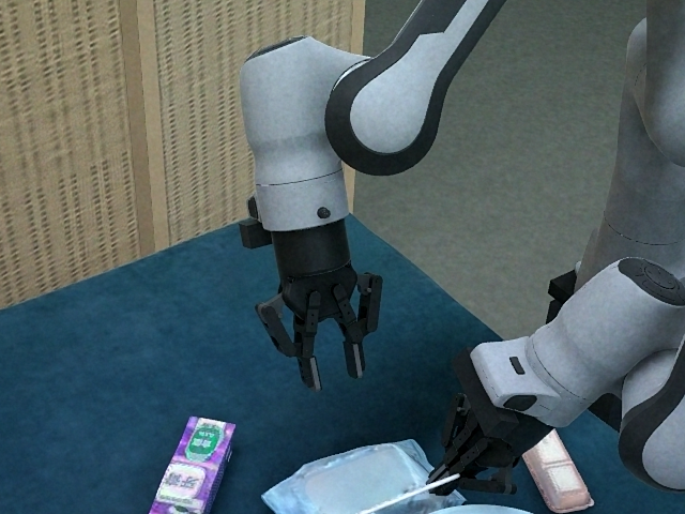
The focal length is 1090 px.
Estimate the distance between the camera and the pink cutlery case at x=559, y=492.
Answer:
1.20 m
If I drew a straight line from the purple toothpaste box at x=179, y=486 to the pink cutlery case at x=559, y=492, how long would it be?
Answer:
0.42 m
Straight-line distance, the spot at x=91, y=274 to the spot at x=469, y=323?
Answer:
0.84 m
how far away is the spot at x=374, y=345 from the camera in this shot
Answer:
1.41 m
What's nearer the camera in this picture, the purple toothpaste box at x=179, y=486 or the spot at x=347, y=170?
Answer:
The purple toothpaste box at x=179, y=486
